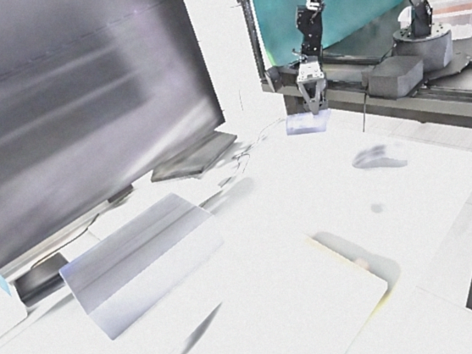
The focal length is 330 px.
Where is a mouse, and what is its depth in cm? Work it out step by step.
Position in the image: (373, 159)
Edges: (351, 155), (410, 153)
Apparent size = sqrt((410 - 351)**2 + (155 - 153)**2) = 59 px
True size ~ 9.9 cm
Distance = focal length * true size / apparent size = 330 * 9.9 / 59 = 55.4 cm
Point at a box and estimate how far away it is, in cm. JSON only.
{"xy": [153, 269], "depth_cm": 43.3}
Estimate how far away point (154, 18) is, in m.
0.634
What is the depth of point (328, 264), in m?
0.419
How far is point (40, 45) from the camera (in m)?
0.523
